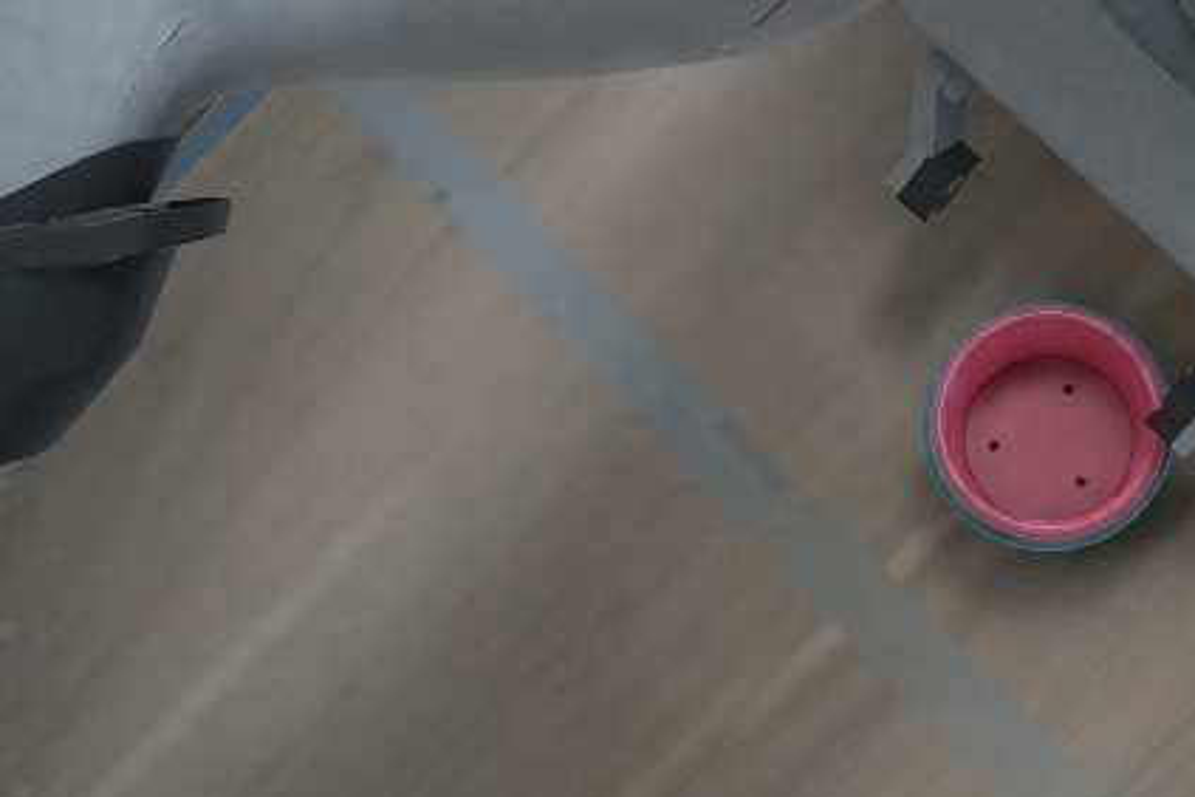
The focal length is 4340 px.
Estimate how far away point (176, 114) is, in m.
0.680
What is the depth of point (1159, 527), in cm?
118.4
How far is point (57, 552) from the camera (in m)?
1.204
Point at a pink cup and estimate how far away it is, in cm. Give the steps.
Location: (1077, 453)
Endpoints: (1048, 305), (1048, 539)
Span in the image = 539 − 305 = 234 px
Real span ≈ 6.2 cm
Distance from the camera = focal length × real span ÷ span in the image = 4340 × 6.2 ÷ 234 = 115.0 cm
